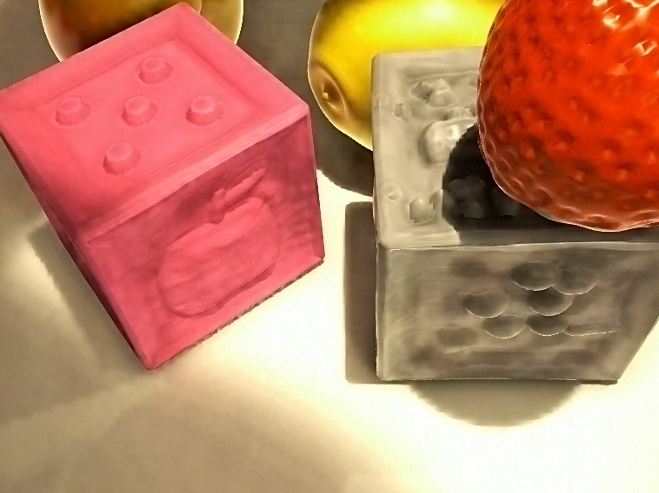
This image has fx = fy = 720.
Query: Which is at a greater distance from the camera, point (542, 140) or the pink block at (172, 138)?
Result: The pink block at (172, 138)
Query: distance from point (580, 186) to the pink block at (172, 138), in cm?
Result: About 8.5 centimetres
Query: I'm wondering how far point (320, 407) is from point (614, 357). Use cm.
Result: About 6.5 centimetres
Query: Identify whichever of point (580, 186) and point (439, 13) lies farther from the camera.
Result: Point (439, 13)
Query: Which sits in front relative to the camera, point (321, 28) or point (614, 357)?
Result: Point (614, 357)
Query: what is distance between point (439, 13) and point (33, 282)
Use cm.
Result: About 12.6 centimetres
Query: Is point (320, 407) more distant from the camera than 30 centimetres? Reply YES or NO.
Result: NO
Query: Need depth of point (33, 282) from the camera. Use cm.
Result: About 19.3 centimetres
